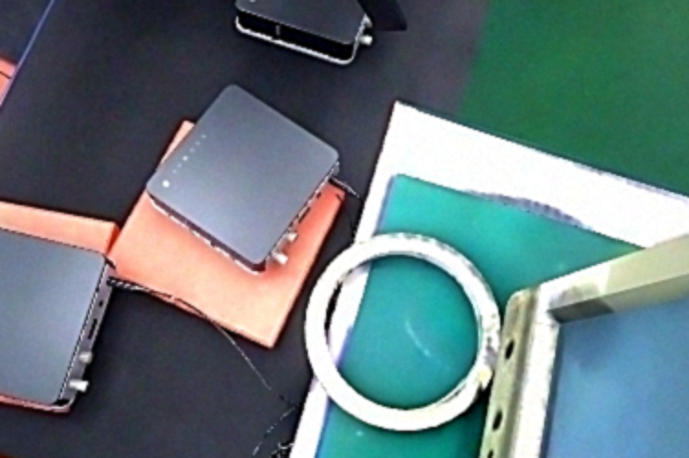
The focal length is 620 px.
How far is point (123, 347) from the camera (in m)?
0.466
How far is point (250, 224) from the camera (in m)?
0.449
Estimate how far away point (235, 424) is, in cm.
45.7
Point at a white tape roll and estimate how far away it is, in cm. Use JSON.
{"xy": [484, 334], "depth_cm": 30.0}
